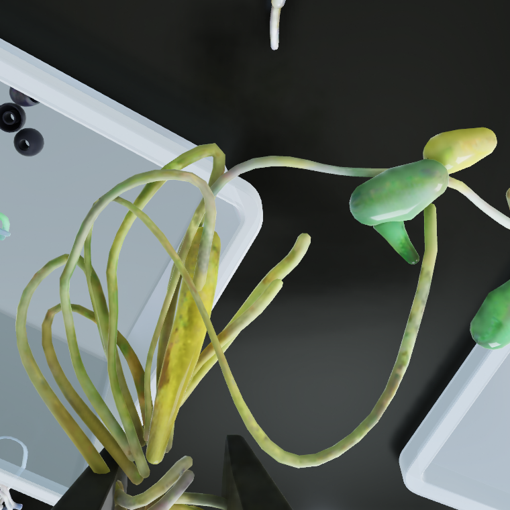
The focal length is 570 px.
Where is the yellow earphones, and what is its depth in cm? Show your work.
Pixel: (387, 204)
Opposite edges: (270, 155), (303, 467)
Size in the image = √((303 - 270)² + (467 - 155)²) = 314 px
Real size ≈ 4.4 cm
Distance = focal length × real size / size in the image = 570 × 4.4 / 314 = 8.0 cm
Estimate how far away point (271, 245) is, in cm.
23.0
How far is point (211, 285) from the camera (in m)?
0.086
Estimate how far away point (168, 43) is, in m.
0.205
